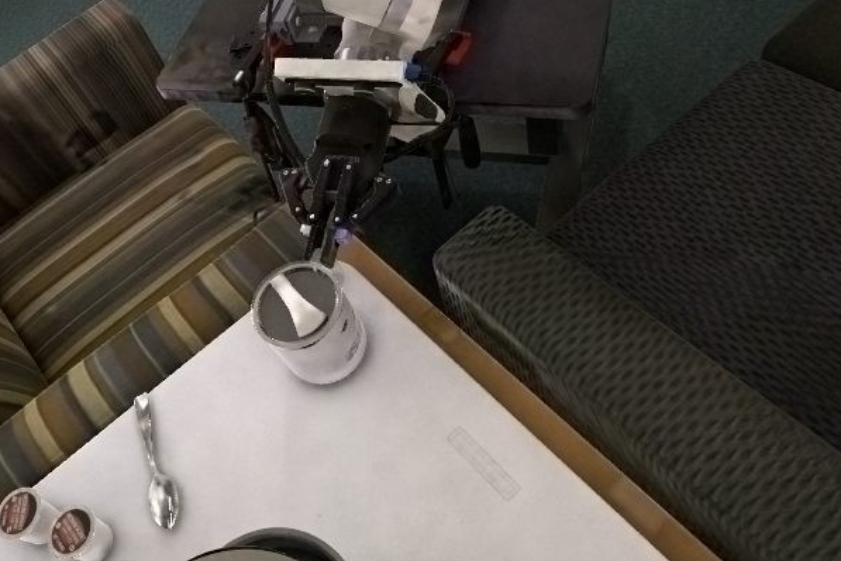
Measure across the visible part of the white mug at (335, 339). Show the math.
True size: about 8.4 cm
Edge pixels: (293, 371), (361, 321)
Apparent size = sqrt((361 - 293)^2 + (371 - 321)^2) = 84 px
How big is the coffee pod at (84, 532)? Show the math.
True size: about 5.9 cm
Edge pixels: (49, 529), (112, 536)
Apparent size = sqrt((112 - 49)^2 + (536 - 529)^2) = 63 px
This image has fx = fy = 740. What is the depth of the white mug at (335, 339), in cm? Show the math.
Distance = focal length * true size / apparent size = 740 * 8.4 / 84 = 74.0 cm
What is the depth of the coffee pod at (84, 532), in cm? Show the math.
Distance = focal length * true size / apparent size = 740 * 5.9 / 63 = 69.3 cm
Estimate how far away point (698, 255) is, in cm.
98.2
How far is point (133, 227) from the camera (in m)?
1.308
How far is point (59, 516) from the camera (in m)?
0.705
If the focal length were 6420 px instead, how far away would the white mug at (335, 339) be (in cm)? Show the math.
Distance = focal length * true size / apparent size = 6420 * 8.4 / 84 = 642.0 cm
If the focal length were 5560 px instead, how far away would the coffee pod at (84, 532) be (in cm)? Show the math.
Distance = focal length * true size / apparent size = 5560 * 5.9 / 63 = 520.7 cm
